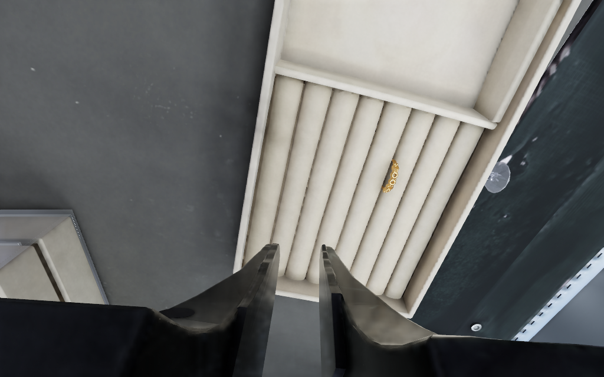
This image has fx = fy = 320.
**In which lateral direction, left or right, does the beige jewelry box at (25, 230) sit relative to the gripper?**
Left.

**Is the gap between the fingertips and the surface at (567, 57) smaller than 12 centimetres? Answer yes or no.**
No.

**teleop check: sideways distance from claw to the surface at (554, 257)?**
Right 18.7 centimetres.

